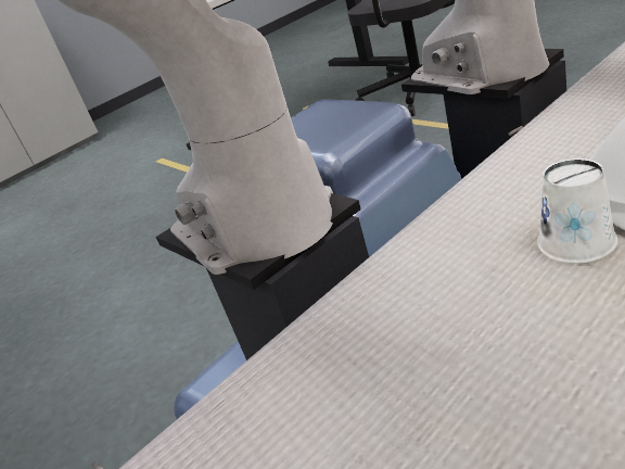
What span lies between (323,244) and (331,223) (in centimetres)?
2.9

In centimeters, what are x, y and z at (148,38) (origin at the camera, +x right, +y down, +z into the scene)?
(-14.7, -17.5, 54.3)

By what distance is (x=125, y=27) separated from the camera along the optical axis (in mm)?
535

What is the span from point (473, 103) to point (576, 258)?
0.48 m

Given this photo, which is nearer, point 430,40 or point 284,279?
point 284,279

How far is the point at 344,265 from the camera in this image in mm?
705

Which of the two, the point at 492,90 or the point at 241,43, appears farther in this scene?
the point at 492,90

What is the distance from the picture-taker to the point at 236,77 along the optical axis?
57.3 cm

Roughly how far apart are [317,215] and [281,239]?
5.1 cm

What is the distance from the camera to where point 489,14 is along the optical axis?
2.851ft

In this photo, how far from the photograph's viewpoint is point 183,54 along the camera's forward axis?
55.2 cm

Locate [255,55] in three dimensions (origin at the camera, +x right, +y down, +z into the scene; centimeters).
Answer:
(-5.5, -17.1, 58.0)

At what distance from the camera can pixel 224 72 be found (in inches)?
22.30

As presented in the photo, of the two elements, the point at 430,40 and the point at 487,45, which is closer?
the point at 487,45

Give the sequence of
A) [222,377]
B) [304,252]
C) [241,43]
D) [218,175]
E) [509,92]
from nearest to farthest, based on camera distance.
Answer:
[241,43]
[218,175]
[304,252]
[509,92]
[222,377]

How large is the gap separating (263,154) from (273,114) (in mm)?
42

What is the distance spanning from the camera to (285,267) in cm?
65.4

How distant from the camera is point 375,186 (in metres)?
0.88

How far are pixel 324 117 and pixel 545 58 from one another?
0.35 m

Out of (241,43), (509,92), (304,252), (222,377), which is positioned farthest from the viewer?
(222,377)

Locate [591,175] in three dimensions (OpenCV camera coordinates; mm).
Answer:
(244, -52, 519)

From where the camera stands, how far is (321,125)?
0.93 m

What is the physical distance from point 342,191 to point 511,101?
0.30 metres
